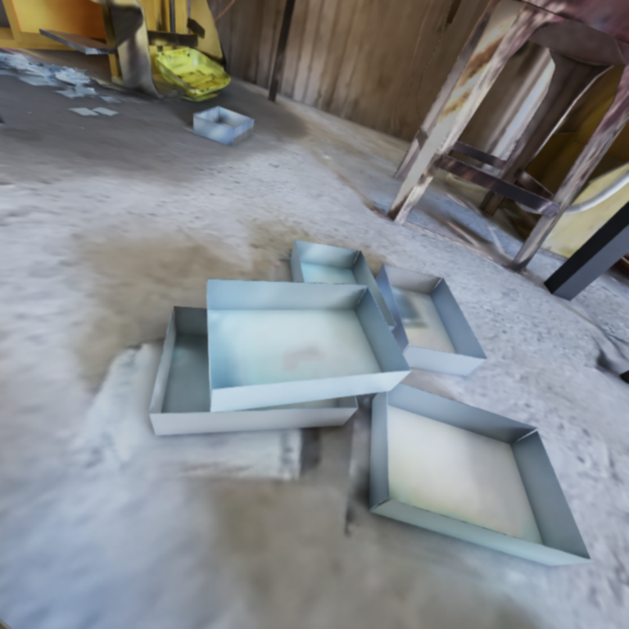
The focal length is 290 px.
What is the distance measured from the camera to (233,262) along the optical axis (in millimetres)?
474

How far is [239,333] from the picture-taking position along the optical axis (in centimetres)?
31.3

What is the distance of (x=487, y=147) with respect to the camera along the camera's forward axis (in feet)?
5.643

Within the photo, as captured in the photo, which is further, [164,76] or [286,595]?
[164,76]

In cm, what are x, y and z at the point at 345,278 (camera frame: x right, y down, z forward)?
(5.6, -6.6, 52.8)

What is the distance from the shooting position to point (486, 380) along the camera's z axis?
1.451 feet

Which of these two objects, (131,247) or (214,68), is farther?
(214,68)

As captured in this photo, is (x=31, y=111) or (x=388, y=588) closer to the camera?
(x=388, y=588)

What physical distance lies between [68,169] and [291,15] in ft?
4.467

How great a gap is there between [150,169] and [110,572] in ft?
2.229

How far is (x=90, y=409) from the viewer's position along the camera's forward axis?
0.266 m

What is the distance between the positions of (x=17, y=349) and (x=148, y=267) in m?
0.173

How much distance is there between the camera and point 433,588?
24.3 centimetres

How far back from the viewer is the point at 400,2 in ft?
4.585

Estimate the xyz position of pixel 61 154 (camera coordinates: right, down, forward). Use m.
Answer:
(-0.493, -0.311, 0.563)

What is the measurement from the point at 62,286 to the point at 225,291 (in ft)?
0.707

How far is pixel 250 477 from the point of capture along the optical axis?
263 mm
